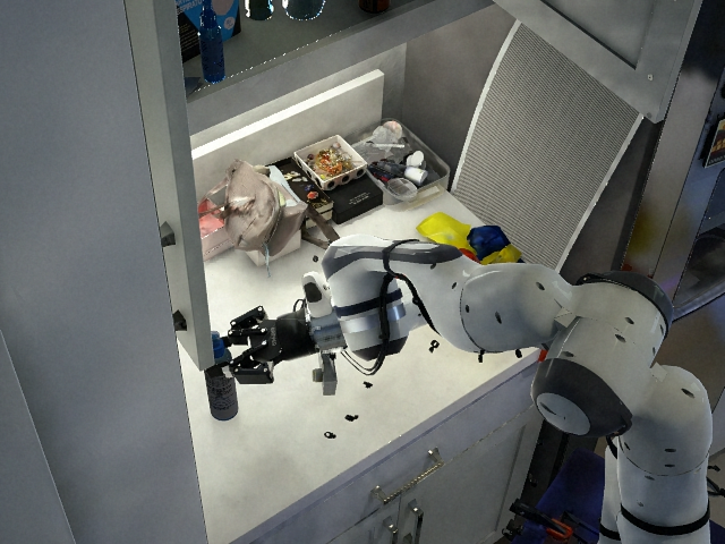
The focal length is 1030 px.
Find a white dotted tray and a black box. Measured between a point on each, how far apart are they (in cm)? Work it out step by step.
White dotted tray: pixel (355, 171), depth: about 205.1 cm
Black box: pixel (358, 198), depth: about 203.7 cm
Difference across the image: about 5.5 cm
Depth difference = 205.1 - 203.7 = 1.4 cm
Total distance = sqrt(difference across the image^2 + depth difference^2) = sqrt(5.5^2 + 1.4^2) = 5.7 cm
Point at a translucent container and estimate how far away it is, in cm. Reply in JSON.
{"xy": [424, 196], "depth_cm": 207.0}
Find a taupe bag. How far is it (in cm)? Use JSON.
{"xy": [270, 229], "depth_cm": 185.2}
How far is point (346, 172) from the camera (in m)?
2.04
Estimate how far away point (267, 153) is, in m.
2.04
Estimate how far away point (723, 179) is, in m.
1.62
